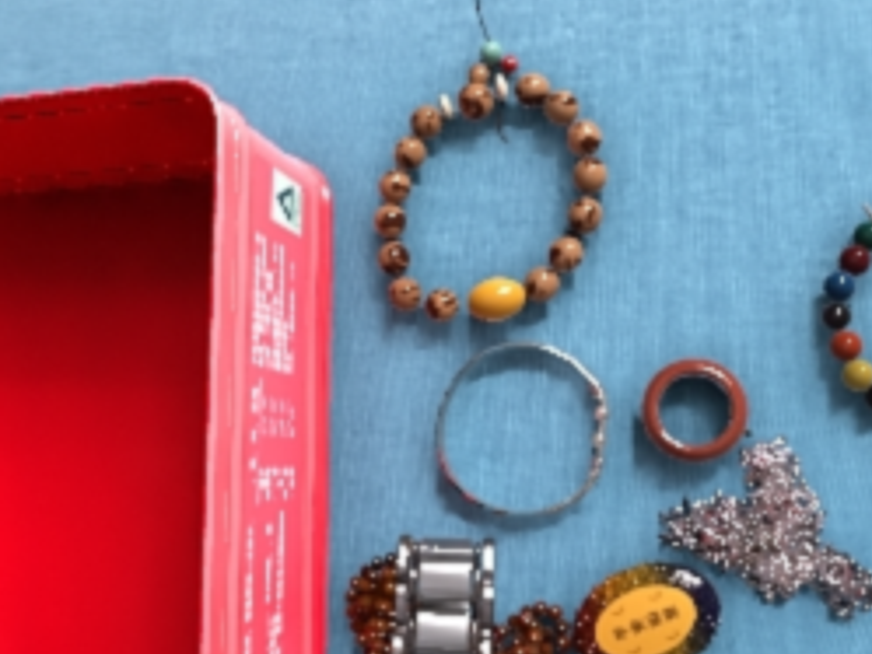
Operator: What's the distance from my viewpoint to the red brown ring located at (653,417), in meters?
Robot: 0.255 m
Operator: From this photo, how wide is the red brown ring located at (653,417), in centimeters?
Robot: 2.8 cm
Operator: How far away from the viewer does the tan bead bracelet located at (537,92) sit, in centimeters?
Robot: 27.6 cm
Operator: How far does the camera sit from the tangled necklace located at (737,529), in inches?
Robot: 9.9 in
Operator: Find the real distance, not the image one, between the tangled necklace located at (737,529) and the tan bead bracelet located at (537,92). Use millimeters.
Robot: 138 mm
